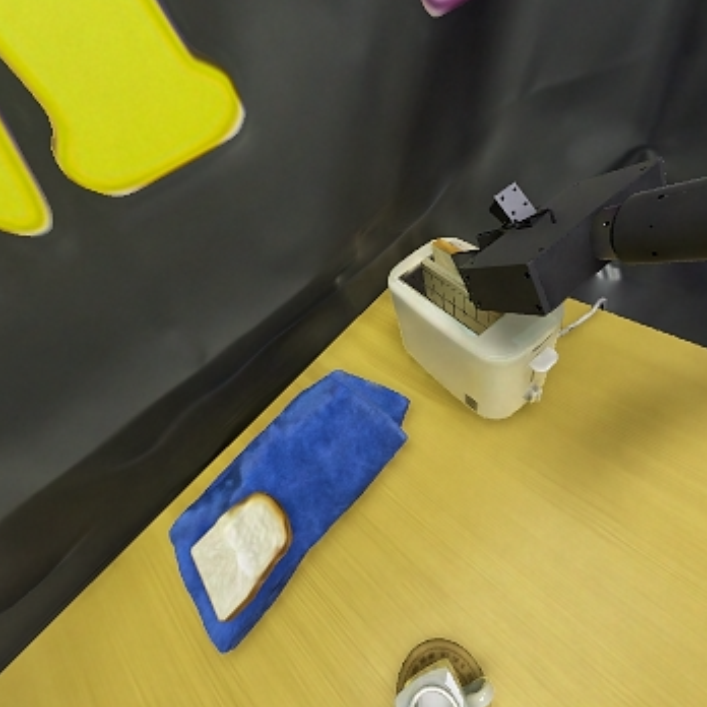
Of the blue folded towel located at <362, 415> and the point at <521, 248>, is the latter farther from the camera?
no
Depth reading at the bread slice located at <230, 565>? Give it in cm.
The bread slice located at <230, 565> sits about 42.2 cm away.
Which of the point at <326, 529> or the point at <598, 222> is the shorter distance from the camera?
That would be the point at <598, 222>.
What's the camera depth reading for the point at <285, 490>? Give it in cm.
About 47.5 cm from the camera.
